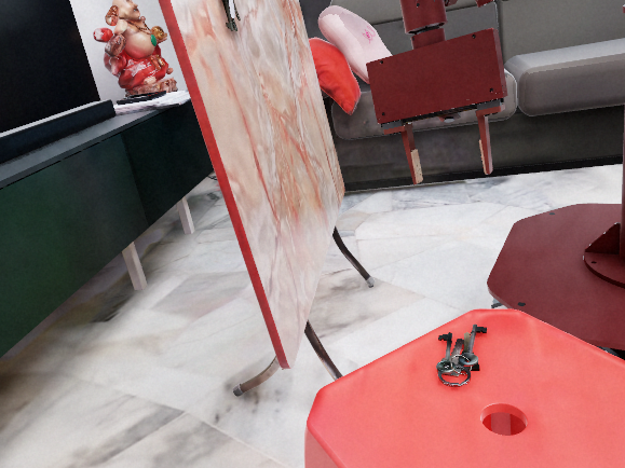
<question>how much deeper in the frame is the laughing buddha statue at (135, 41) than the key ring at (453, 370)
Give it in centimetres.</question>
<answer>Approx. 151.1 centimetres</answer>
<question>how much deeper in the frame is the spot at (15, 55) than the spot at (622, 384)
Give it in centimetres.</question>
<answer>Approx. 108.6 centimetres</answer>
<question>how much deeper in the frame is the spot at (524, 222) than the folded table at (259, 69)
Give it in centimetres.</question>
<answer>Approx. 27.7 centimetres</answer>
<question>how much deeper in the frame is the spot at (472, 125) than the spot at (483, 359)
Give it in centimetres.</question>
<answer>Approx. 158.7 centimetres</answer>
